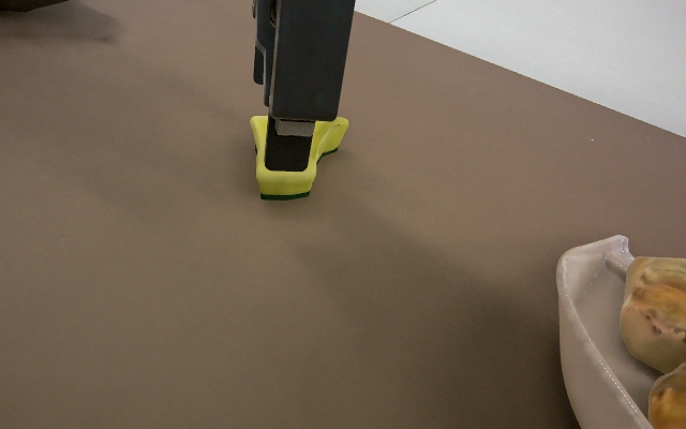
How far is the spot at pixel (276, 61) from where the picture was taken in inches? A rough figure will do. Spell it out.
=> eight inches
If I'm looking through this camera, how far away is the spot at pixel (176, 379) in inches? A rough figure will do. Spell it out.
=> eight inches
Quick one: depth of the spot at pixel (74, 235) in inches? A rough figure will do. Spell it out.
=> ten inches
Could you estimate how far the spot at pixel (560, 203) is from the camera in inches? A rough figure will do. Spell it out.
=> thirteen inches
